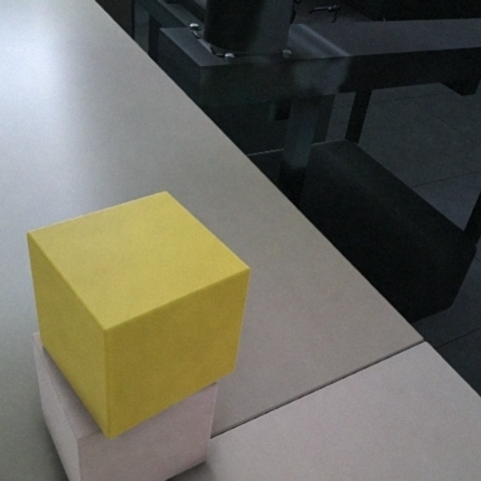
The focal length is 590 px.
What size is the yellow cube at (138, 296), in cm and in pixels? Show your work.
Physical size: about 8.7 cm
Edges: (46, 348), (228, 247)
Size in the image = sqrt((228 - 46)^2 + (348 - 247)^2) = 208 px
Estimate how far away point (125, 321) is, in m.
0.191
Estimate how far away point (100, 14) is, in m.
0.742
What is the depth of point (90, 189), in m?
0.447
